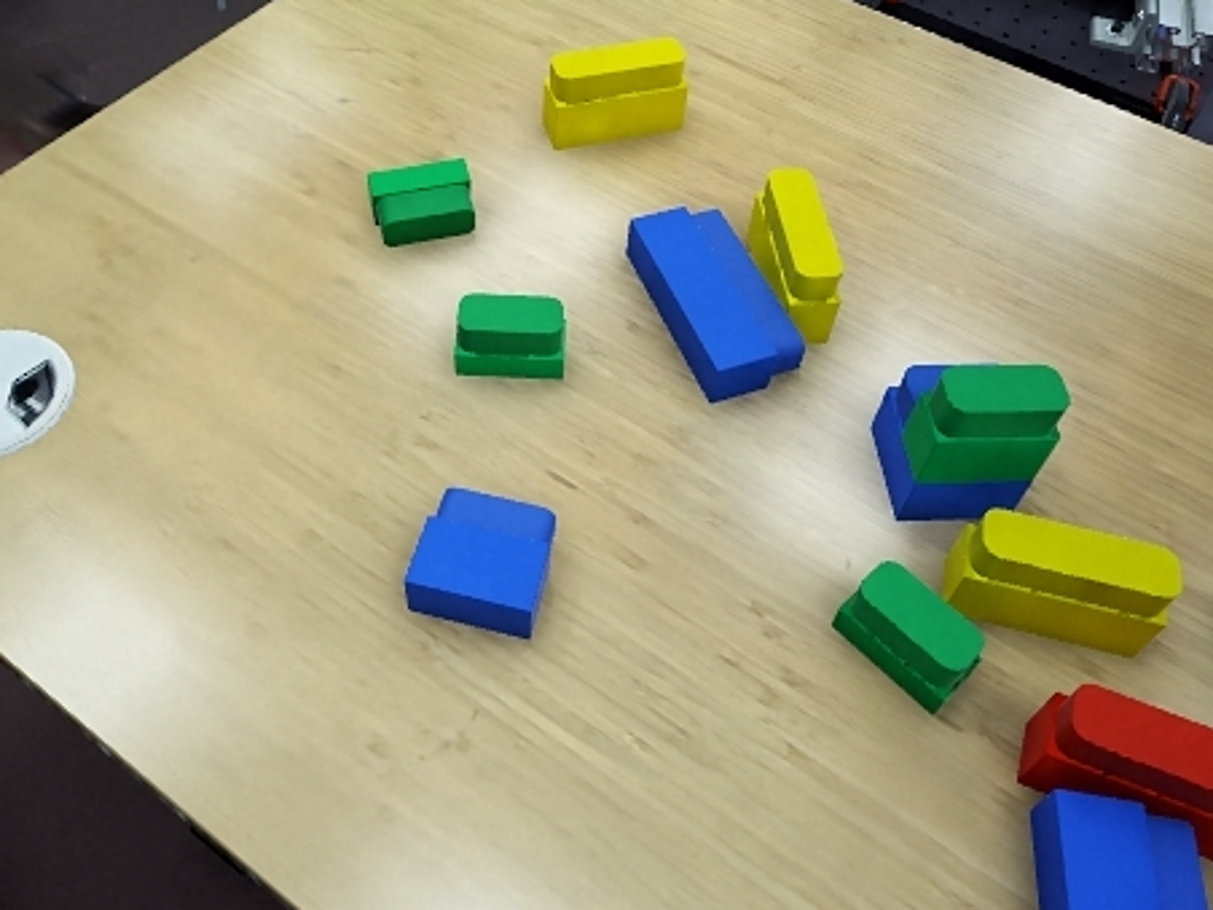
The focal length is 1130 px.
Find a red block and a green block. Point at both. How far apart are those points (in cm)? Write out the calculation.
Red block: at (1088, 742), depth ≈ 47.8 cm
Green block: at (479, 350), depth ≈ 64.4 cm
Difference across the image ≈ 31.9 cm
Depth difference = 64.4 - 47.8 = 16.6 cm
Distance = √(difference across the image² + depth difference²) = √(31.9² + 16.6²) = 36.0 cm
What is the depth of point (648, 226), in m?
0.698
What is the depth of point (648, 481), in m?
0.620
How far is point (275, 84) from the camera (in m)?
0.820
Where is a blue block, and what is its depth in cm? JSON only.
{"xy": [1120, 895], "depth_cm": 46.6}
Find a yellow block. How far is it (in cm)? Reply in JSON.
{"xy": [1090, 586], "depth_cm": 53.0}
